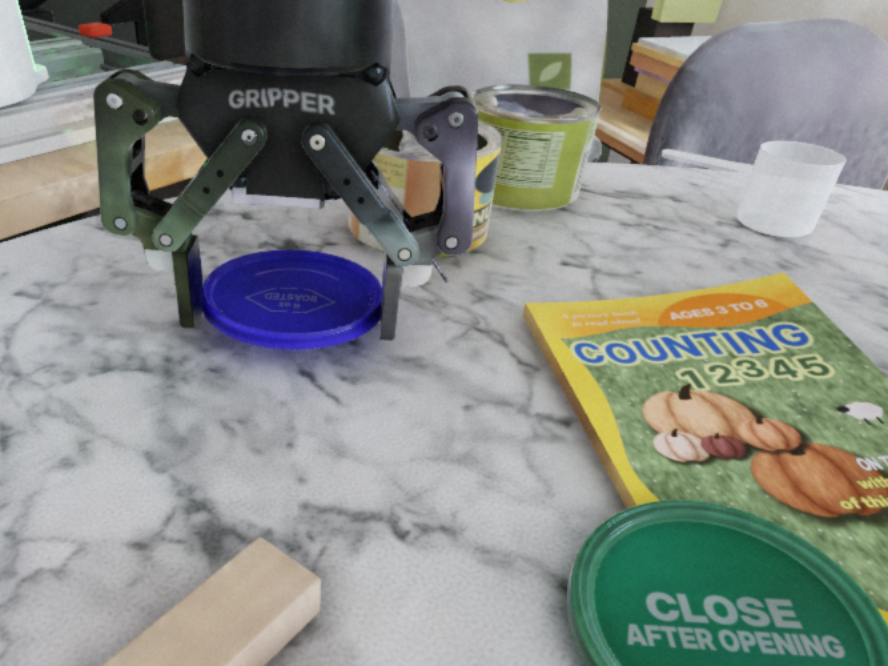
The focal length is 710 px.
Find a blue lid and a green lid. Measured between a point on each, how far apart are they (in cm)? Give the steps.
Blue lid: pixel (286, 307), depth ≈ 32.9 cm
Green lid: pixel (787, 636), depth ≈ 20.1 cm
Offset across the image ≈ 18.5 cm
Depth offset = 32.9 - 20.1 = 12.8 cm
Distance = sqrt(offset across the image^2 + depth offset^2) = sqrt(18.5^2 + 12.8^2) = 22.5 cm
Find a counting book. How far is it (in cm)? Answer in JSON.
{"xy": [767, 436], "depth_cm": 27.3}
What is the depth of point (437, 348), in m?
0.33
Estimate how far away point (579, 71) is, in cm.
147.4
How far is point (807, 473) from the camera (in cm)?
25.8
